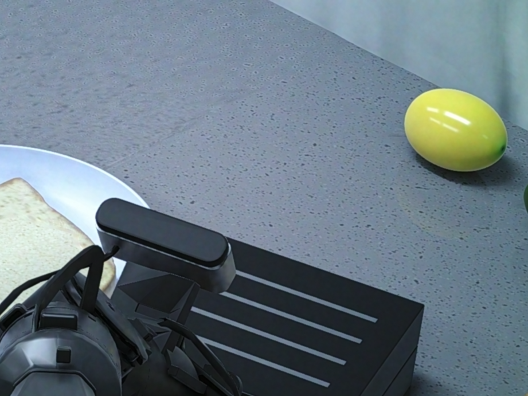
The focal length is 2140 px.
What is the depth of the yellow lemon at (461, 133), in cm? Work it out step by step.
True size ≈ 7.7 cm
Edge pixels: (408, 107), (503, 154)
Size in pixels = √((503 − 408)² + (154 − 107)²) = 106 px
Distance = focal length × true size / size in pixels = 2140 × 7.7 / 106 = 155.5 cm
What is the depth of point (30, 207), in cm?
142.0
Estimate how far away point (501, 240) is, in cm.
146.9
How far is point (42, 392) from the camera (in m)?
0.842
